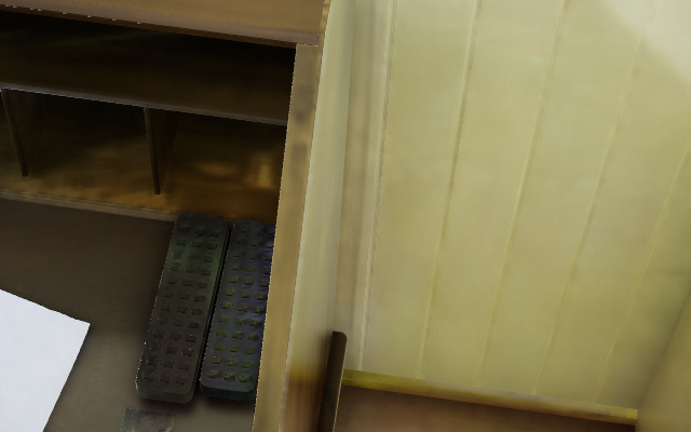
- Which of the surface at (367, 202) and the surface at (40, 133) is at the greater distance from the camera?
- The surface at (367, 202)
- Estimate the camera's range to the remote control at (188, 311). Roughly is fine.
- 4 feet
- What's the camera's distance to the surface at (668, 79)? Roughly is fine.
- 5 feet
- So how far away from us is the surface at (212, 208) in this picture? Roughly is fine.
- 4 feet
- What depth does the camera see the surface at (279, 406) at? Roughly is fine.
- 4 feet
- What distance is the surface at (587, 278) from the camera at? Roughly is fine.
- 6 feet
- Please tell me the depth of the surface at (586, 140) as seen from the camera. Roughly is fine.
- 5 feet
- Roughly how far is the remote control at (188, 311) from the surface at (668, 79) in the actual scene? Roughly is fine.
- 2 feet
